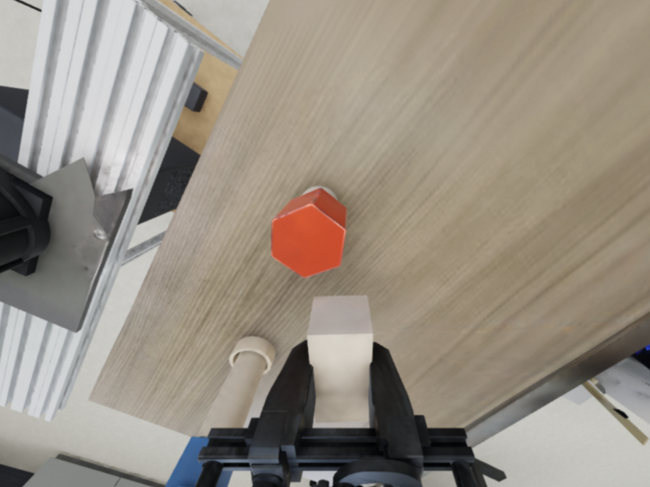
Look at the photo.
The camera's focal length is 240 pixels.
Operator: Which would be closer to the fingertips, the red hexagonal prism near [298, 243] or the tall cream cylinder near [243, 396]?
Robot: red hexagonal prism
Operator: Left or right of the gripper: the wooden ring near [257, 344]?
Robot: left
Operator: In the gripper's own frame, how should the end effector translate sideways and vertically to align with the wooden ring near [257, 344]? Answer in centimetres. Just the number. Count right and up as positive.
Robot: (-9.0, -8.4)
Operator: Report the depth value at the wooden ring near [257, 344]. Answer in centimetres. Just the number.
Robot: 24.4
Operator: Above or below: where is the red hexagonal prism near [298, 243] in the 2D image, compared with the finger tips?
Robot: above
